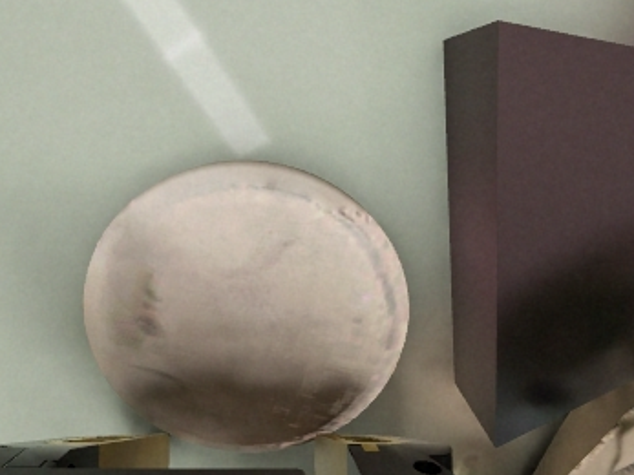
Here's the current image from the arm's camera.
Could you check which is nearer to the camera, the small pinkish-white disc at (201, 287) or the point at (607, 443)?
small pinkish-white disc at (201, 287)
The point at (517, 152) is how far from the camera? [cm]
10.4
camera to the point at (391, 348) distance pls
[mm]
143
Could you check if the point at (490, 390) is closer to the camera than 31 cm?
yes
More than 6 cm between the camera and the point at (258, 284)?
yes
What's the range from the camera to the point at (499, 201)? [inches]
4.2
